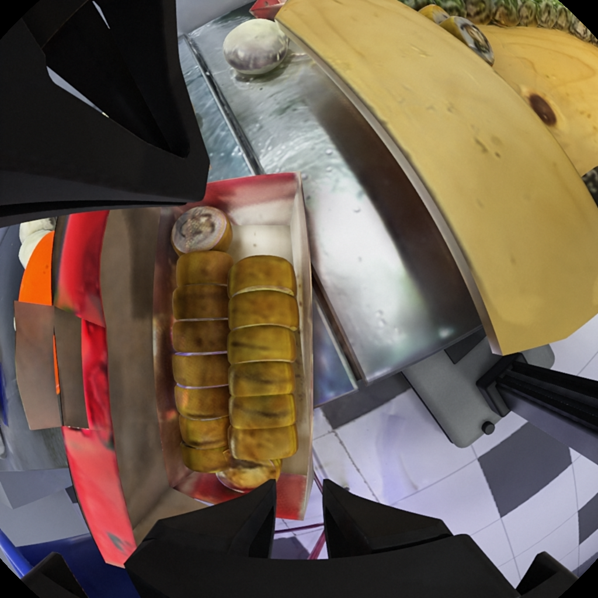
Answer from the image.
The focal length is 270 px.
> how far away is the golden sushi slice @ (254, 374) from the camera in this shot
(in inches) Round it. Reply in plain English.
Estimated at 6 inches.
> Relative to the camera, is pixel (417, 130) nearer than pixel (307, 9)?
yes
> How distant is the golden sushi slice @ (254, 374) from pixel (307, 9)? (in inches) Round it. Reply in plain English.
The distance is about 10 inches.
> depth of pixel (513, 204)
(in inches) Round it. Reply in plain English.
3 inches, roughly.
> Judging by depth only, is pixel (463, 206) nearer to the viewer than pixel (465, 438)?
yes
